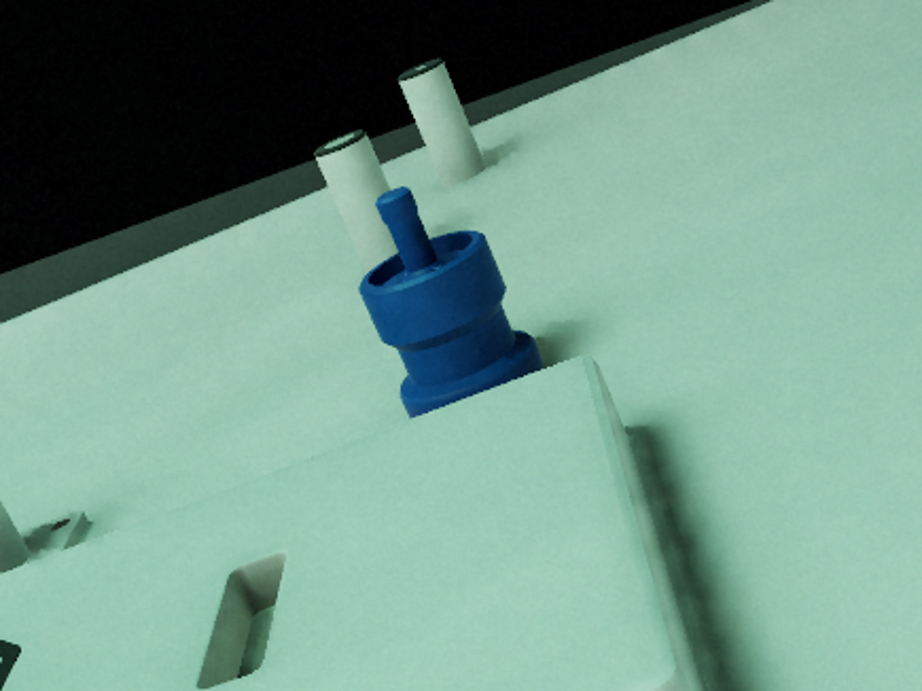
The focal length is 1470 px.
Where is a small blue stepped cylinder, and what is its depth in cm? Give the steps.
Pixel: (439, 350)
Opposite edges: (371, 317), (497, 267)
Apparent size = √((497 - 371)² + (317 - 267)²) = 136 px
Real size ≈ 1.3 cm
Depth = focal length · real size / apparent size = 1470 · 1.3 / 136 = 14.1 cm
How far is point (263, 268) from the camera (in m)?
0.24
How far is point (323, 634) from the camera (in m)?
0.09
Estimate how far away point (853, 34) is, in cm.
21.4
